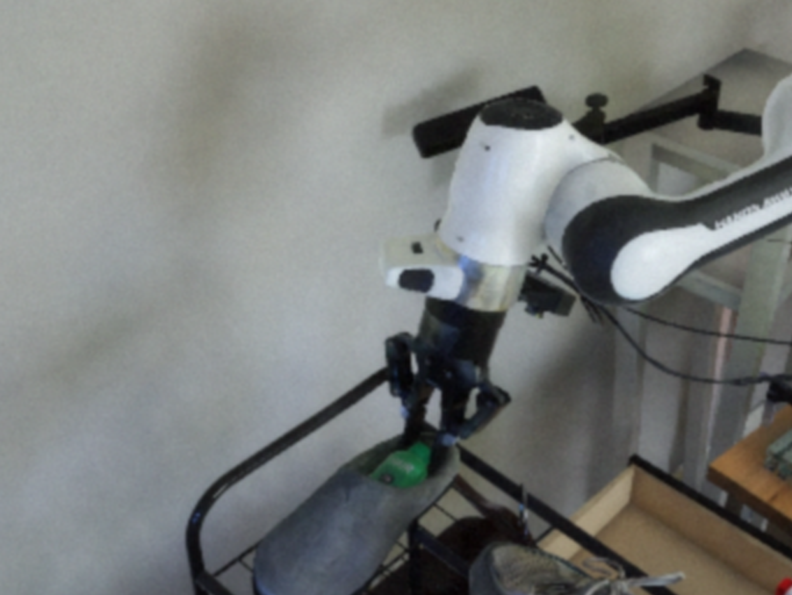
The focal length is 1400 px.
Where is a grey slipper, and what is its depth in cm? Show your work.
Pixel: (319, 556)
Edges: (320, 485), (385, 558)
Size in pixels = sqrt((385 - 320)^2 + (558 - 485)^2) = 98 px
Real size ≈ 9.0 cm
Depth = focal length * real size / size in pixels = 1400 * 9.0 / 98 = 128.6 cm
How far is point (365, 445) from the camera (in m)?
1.98
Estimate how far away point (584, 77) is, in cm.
192.6
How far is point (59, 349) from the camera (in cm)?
147.6
